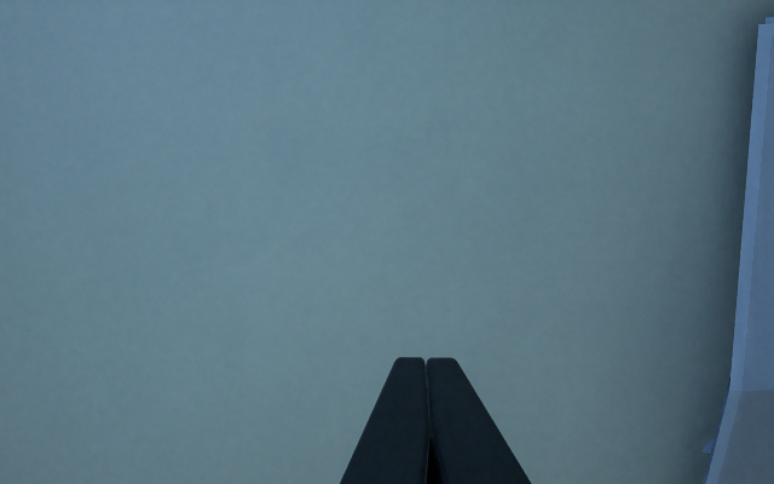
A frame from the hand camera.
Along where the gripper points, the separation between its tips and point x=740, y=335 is 5.9 centimeters.
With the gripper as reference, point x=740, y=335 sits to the right.
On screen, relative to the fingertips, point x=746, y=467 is lower.
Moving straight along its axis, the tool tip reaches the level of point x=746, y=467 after 4.9 centimeters.
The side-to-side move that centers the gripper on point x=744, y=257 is 8.4 centimeters to the right.
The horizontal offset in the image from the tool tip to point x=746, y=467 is 9.8 centimeters to the right.
